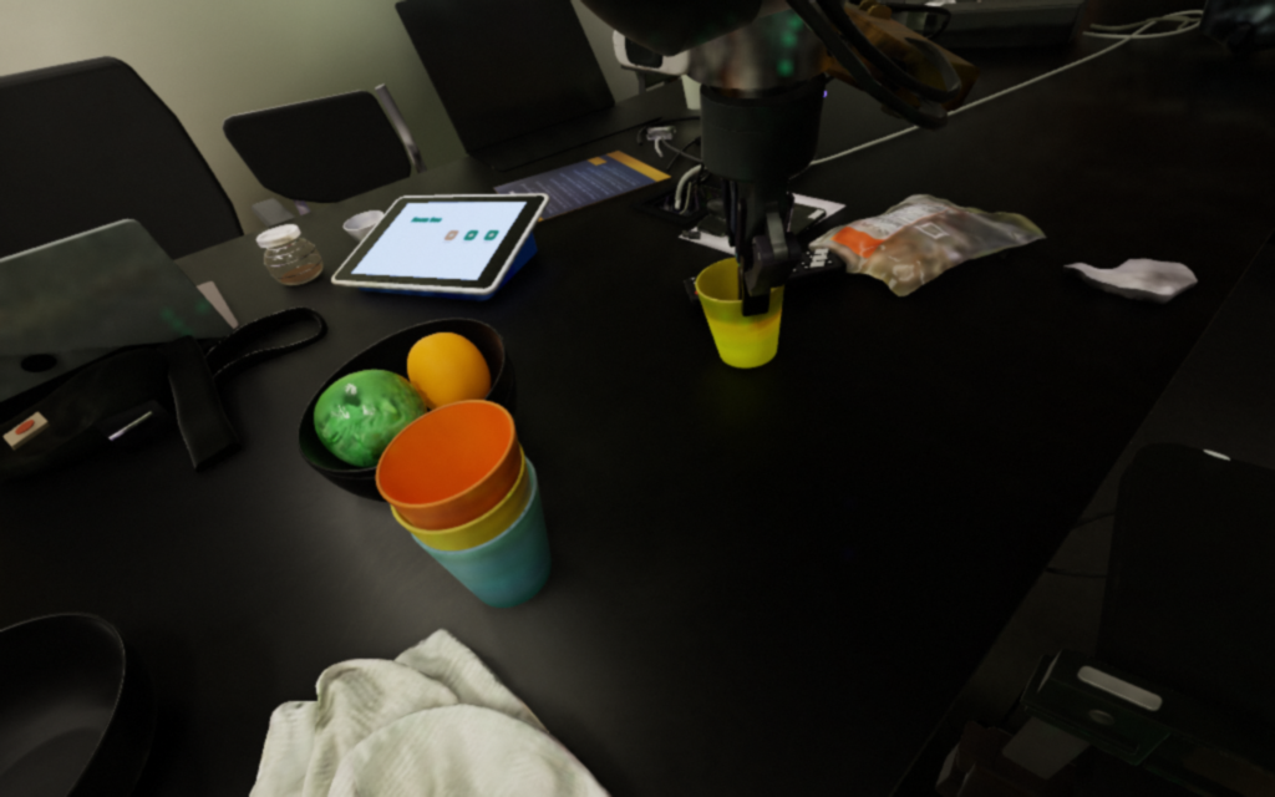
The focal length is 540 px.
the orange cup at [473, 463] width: 3.1 in
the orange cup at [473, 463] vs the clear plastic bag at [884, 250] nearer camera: the orange cup
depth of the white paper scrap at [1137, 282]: 20.0 in
